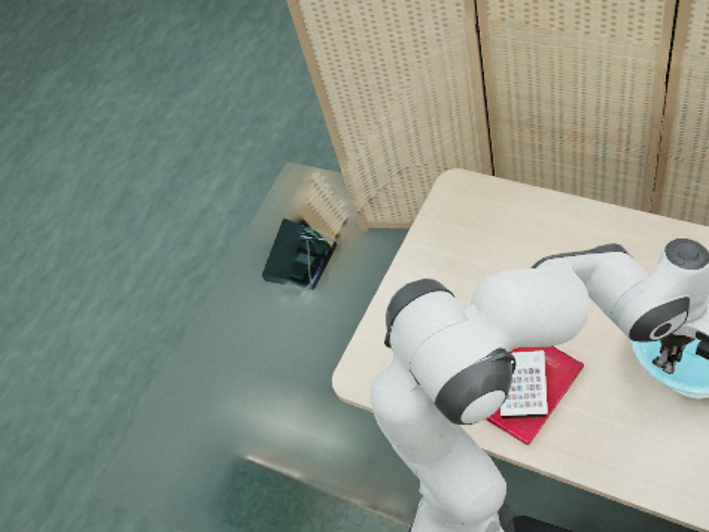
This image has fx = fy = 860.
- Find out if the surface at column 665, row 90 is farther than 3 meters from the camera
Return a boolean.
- false
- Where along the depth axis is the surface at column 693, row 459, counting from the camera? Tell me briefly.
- 1.68 meters, roughly.
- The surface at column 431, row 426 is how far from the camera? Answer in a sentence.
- I'd say 1.21 meters.
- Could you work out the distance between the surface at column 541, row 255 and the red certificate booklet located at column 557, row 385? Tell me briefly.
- Approximately 0.35 meters.
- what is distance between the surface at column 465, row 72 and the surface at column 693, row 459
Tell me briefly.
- Around 1.20 meters.
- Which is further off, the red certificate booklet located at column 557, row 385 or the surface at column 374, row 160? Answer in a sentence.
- That would be the surface at column 374, row 160.
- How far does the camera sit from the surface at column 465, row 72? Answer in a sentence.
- That's 2.36 meters.
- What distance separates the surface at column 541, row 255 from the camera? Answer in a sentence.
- I'd say 2.02 meters.
